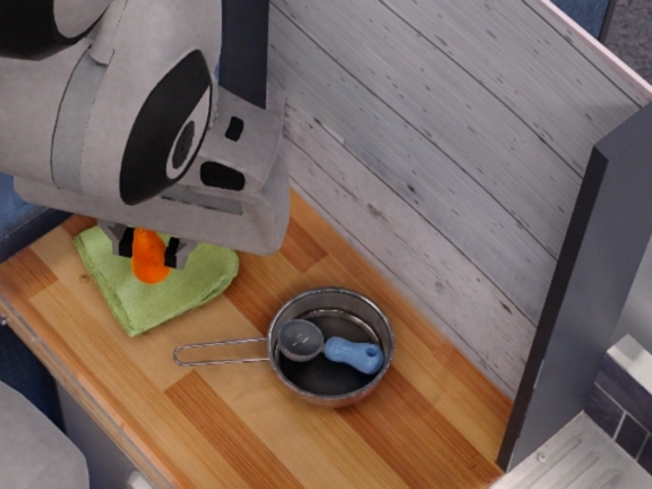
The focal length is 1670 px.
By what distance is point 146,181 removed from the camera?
3.334 ft

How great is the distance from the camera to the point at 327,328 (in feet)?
4.307

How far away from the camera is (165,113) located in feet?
3.298

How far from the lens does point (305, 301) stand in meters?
1.304

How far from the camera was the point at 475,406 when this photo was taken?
1.284 meters

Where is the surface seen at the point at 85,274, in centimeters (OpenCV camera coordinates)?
(-19.2, 2.4, 133.1)

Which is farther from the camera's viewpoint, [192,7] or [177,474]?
[177,474]

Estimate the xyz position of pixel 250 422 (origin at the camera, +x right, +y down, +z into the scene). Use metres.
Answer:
(-0.057, 0.136, 1.268)

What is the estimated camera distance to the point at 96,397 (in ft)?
4.179

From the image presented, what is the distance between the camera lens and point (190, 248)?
4.039ft

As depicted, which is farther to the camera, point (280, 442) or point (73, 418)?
point (73, 418)

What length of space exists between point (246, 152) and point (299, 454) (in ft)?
0.831

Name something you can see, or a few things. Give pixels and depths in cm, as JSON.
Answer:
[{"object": "grey scoop", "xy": [291, 333], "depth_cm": 130.1}]

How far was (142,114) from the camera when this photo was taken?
99.6 centimetres

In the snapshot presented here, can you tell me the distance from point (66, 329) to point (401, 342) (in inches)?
10.35

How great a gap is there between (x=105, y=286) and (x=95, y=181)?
31.8 cm

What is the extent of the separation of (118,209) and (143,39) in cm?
22.0

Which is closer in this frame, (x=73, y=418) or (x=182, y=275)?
(x=182, y=275)
